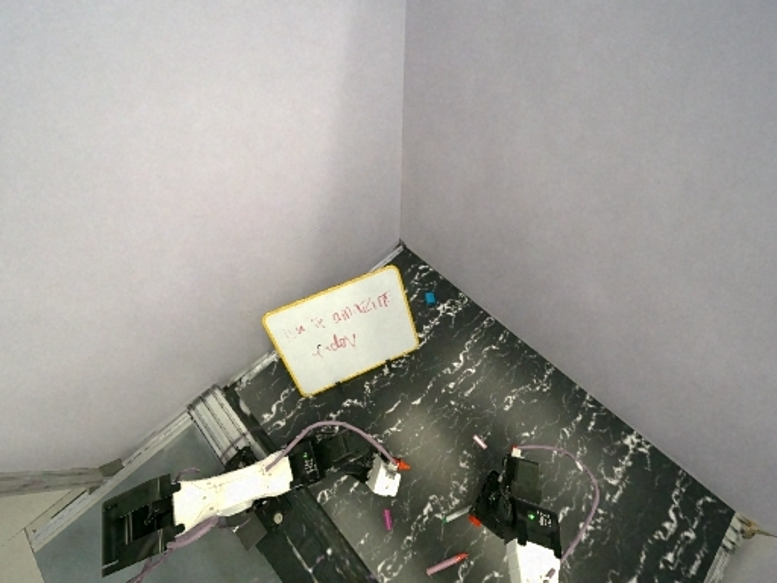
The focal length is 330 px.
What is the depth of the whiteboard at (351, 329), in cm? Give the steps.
Real size ≈ 35.7 cm
Endpoints: (280, 357), (409, 307)
Size in the image = √((409 − 280)² + (357 − 307)²) = 138 px
Distance = focal length × real size ÷ size in the image = 330 × 35.7 ÷ 138 = 85.4 cm
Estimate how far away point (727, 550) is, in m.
0.79
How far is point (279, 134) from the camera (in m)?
0.57
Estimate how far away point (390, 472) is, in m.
0.65
